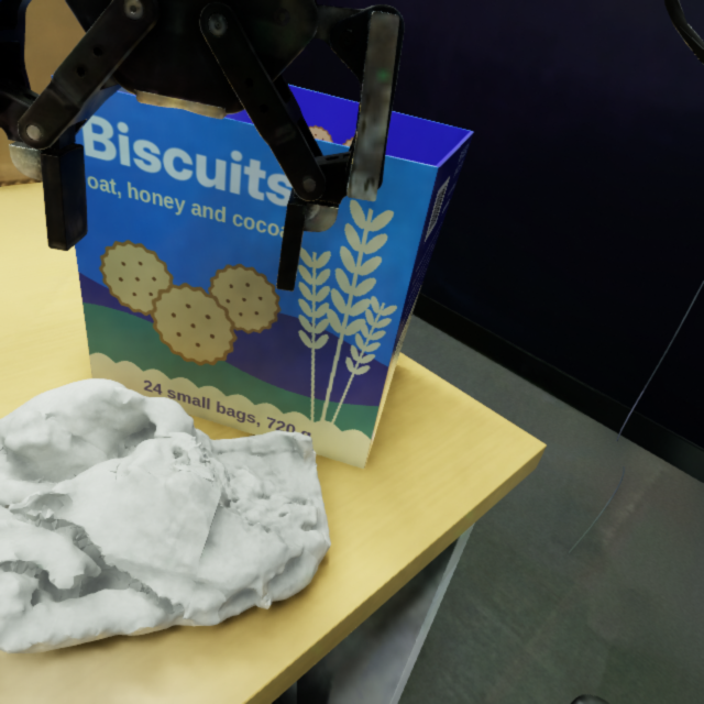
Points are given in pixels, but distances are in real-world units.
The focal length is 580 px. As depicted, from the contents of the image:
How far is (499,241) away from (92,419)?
6.038 feet

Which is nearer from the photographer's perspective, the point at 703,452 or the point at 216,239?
the point at 216,239

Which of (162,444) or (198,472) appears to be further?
(162,444)

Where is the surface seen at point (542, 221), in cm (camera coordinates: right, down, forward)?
(62.2, -42.5, 189.7)

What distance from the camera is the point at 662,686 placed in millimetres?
1172

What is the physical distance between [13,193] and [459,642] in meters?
1.11

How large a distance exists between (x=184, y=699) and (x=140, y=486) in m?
0.11

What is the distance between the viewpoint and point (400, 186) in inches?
13.45

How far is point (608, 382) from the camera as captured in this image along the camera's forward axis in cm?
189.3

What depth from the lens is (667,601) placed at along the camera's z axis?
4.460 ft

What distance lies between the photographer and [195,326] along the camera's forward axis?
0.42 meters

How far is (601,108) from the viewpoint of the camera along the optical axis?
1.69 meters

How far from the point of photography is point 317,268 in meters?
0.38

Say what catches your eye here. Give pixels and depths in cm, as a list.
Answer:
- crumpled grey-white mass [146, 547]: 30.0 cm

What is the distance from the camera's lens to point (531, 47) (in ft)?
5.81

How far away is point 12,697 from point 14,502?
10.3 centimetres

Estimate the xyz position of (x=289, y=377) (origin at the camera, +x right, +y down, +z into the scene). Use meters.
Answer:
(-0.045, 0.019, 0.424)

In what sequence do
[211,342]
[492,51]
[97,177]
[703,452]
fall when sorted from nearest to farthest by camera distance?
[97,177], [211,342], [703,452], [492,51]
